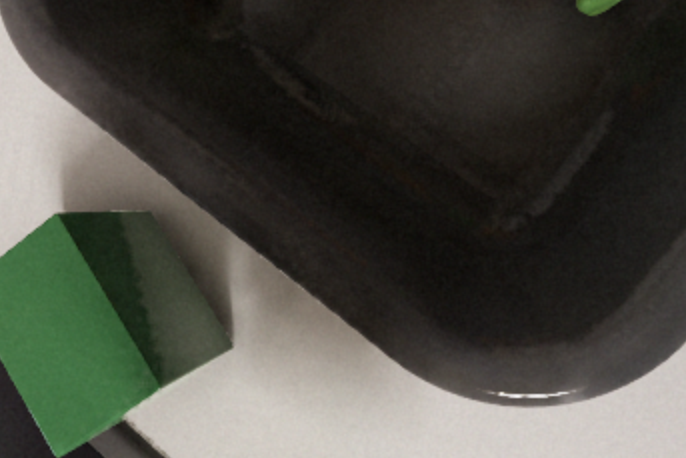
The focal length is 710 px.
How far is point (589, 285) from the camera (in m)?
0.150
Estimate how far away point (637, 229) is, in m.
0.147
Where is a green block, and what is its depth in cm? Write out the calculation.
Pixel: (49, 313)
Endpoints: (39, 226), (147, 405)
Size in pixels = sqrt((147 - 39)^2 + (405 - 226)^2) = 209 px
True size ≈ 3.8 cm
Depth = focal length * true size / size in pixels = 710 * 3.8 / 209 = 12.9 cm
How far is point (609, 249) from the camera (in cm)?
15.4
